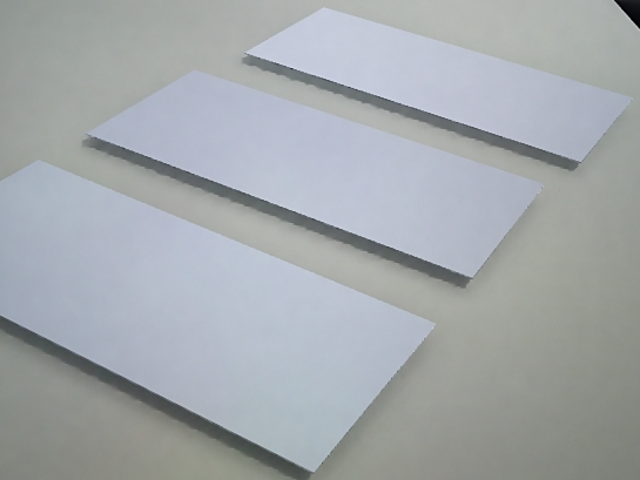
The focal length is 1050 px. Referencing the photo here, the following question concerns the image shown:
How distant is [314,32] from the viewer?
0.239m

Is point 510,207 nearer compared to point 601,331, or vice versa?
point 601,331

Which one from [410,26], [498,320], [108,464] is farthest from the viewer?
[410,26]

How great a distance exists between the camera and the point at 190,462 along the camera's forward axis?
0.423ft

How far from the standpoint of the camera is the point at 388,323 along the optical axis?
0.152 meters

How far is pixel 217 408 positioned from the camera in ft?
0.440

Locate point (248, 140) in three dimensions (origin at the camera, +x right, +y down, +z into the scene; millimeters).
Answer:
(-13, -18, 194)

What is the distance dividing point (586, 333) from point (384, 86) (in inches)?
3.15

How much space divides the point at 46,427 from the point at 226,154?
0.071m

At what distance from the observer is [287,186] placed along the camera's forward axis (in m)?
0.181

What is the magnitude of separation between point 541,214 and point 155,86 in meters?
0.082

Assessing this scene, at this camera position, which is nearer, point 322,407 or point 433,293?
point 322,407

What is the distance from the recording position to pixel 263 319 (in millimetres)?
150

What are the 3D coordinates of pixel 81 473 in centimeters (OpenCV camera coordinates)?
(-2.9, 2.8, 12.6)

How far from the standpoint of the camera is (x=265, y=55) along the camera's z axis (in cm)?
22.6

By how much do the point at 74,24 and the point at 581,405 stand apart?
0.148 metres

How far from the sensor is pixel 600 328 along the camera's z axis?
15.9 cm

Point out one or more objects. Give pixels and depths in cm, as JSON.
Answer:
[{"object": "white strip", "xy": [365, 62], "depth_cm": 22.7}]
